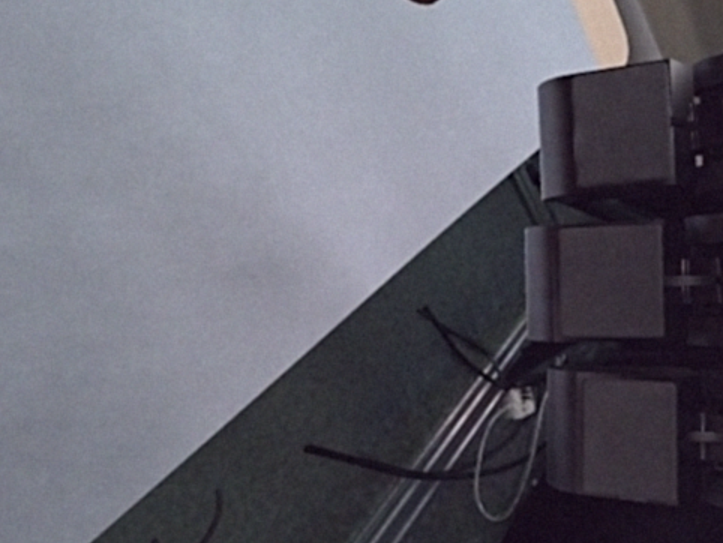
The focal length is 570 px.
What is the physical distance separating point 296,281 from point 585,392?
0.410 feet

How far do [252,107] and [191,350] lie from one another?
0.312ft

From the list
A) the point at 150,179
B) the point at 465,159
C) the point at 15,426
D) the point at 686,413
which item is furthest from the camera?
the point at 465,159

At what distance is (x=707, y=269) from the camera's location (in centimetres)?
13.0

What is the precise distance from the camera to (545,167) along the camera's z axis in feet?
0.457

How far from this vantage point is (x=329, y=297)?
23.0cm

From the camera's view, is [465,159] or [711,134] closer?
[711,134]

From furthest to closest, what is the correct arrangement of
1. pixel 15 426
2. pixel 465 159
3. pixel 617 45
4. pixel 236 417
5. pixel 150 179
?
pixel 236 417
pixel 617 45
pixel 465 159
pixel 150 179
pixel 15 426

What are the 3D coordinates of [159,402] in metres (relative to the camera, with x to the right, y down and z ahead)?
(-0.065, 0.043, 0.187)

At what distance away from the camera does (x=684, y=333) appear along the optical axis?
0.132 meters

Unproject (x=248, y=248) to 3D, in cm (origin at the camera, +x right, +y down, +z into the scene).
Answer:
(-4.2, -0.8, 21.3)

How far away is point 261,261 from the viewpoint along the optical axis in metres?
0.216

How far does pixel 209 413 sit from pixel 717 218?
0.534ft

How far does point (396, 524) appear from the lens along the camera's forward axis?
1.006 metres

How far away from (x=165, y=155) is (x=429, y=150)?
0.415ft

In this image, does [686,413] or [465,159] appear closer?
[686,413]

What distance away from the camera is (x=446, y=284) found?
1.176 meters

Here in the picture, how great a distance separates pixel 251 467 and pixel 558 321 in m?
0.833

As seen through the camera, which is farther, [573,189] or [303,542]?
[303,542]

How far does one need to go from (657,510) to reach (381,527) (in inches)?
20.87

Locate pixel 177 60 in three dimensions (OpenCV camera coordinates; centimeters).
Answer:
(-6.5, -7.5, 20.8)

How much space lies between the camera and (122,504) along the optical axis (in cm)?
17.6

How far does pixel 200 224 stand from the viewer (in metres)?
0.204
